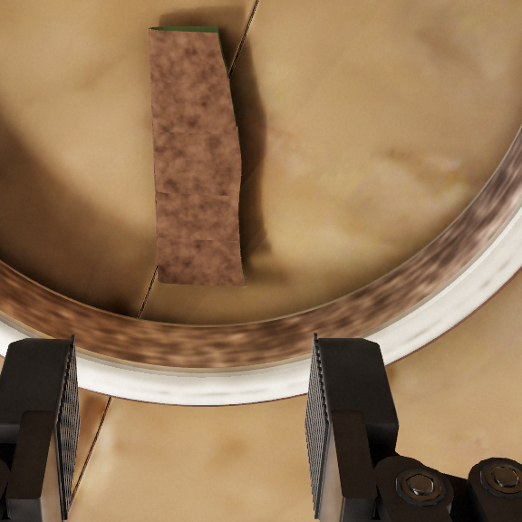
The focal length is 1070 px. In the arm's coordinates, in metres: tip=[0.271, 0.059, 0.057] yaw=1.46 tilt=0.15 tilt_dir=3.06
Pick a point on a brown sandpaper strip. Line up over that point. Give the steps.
Brown sandpaper strip: at (195, 207)
Spot straight below the gripper: (200, 153)
Error right in the image ≈ -0.001 m
Error up in the image ≈ -0.012 m
Image right, in the arm's axes = (cos(yaw), sin(yaw)) = (cos(1.46), sin(1.46)) = (0.111, 0.994)
Image up, in the arm's axes = (-sin(yaw), cos(yaw)) = (-0.994, 0.111)
Move = error right × image right + error up × image up = -0.001 × (0.111, 0.994) + (-0.012) × (-0.994, 0.111) = (0.012, -0.002) m
Target = tip + move = (0.271, 0.059) + (0.012, -0.002) = (0.283, 0.057) m
Distance to move = √(0.012² + (-0.002)²) = 0.012 m
Lined up already (within 0.02 m)? 0.012 < 0.02, so yes
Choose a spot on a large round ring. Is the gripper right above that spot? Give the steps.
Large round ring: at (137, 353)
Spot straight below the gripper: (200, 153)
Error right in the image ≈ -0.013 m
Error up in the image ≈ -0.042 m
Image right, in the arm's axes = (cos(yaw), sin(yaw)) = (cos(1.46), sin(1.46)) = (0.111, 0.994)
Image up, in the arm's axes = (-sin(yaw), cos(yaw)) = (-0.994, 0.111)
Move = error right × image right + error up × image up = -0.013 × (0.111, 0.994) + (-0.042) × (-0.994, 0.111) = (0.040, -0.018) m
Target = tip + move = (0.271, 0.059) + (0.040, -0.018) = (0.311, 0.041) m
Distance to move = √(0.040² + (-0.018)²) = 0.044 m
Lined up (within 0.02 m)? 0.044 ≥ 0.02, so no
